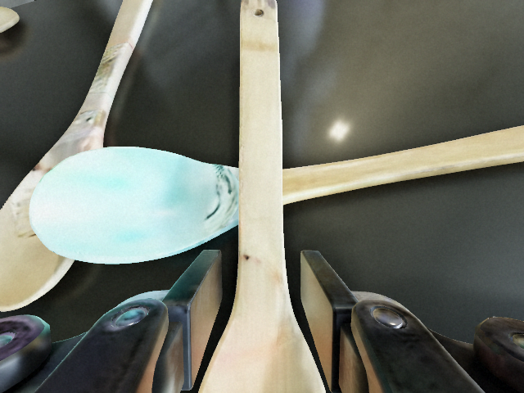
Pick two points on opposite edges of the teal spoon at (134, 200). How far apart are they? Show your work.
Actual span ≈ 5.7 cm
Edges: (134, 146), (134, 262)
Span in pixels = 262 − 146 = 116 px
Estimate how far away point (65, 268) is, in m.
0.098
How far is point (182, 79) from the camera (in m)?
0.150
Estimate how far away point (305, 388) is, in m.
0.078
